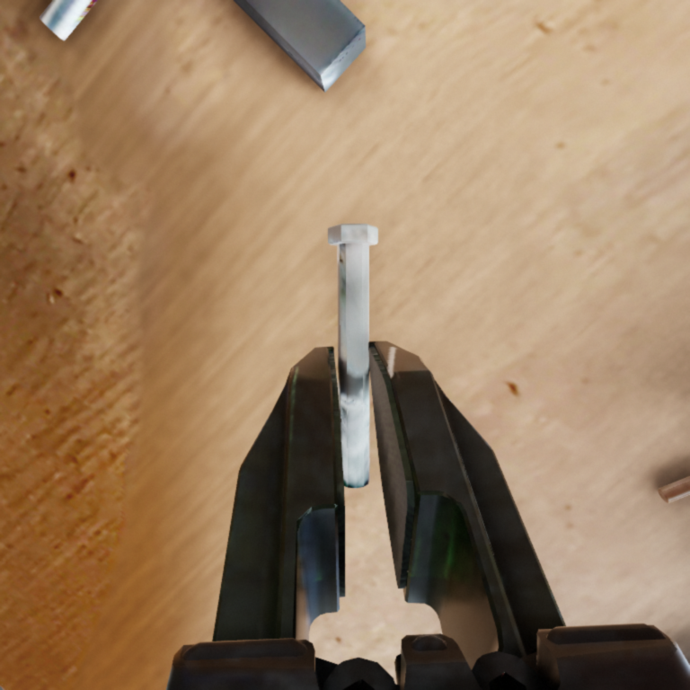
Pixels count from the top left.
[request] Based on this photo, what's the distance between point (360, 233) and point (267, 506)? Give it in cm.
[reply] That's roughly 6.1 centimeters.
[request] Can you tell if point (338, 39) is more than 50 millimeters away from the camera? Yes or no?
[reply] Yes
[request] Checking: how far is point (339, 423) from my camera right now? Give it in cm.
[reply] 7.0 centimeters from the camera.
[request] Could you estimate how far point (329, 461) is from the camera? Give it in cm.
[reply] Looks like 6.3 centimeters.
